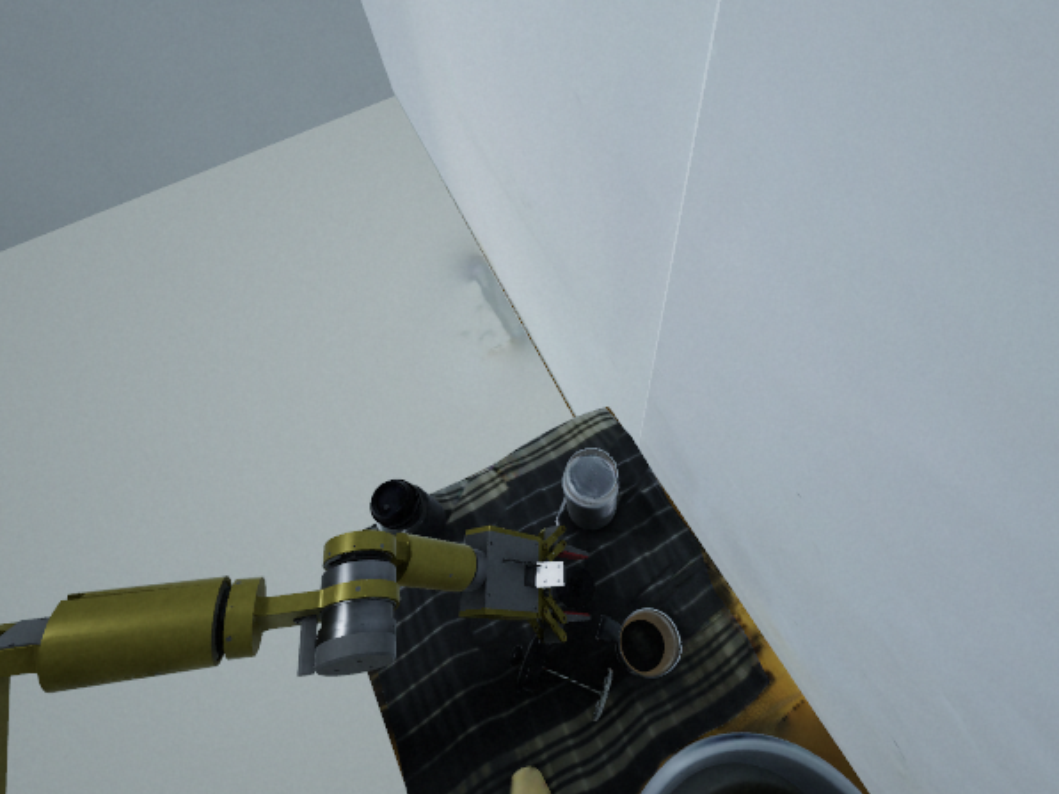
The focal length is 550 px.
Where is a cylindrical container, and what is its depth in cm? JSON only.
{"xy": [583, 484], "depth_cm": 75.1}
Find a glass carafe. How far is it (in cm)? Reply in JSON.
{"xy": [649, 635], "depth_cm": 77.0}
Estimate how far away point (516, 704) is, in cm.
73.7
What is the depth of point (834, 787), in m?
0.595
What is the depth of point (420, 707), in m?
0.737
